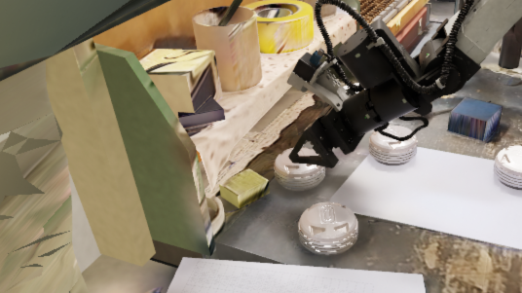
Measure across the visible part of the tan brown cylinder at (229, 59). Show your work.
Actual size ≈ 13.2 cm
Edge pixels: (222, 5), (234, 91)
Apparent size = √((234 − 222)² + (91 − 5)²) = 87 px
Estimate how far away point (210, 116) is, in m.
0.69
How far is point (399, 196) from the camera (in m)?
0.82
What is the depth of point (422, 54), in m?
0.70
